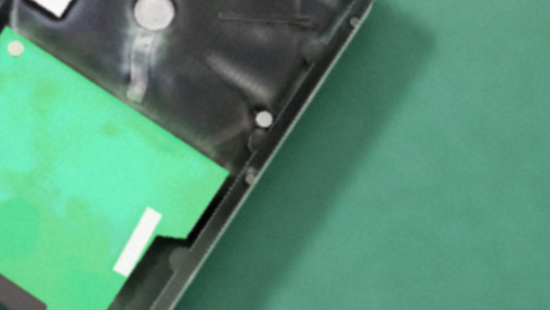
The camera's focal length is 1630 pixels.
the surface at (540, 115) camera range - 54 centimetres
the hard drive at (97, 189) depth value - 50 centimetres
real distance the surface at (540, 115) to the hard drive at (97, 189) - 15 centimetres
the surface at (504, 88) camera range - 54 centimetres
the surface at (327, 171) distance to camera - 53 centimetres
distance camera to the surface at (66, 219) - 50 centimetres
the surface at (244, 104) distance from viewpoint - 51 centimetres
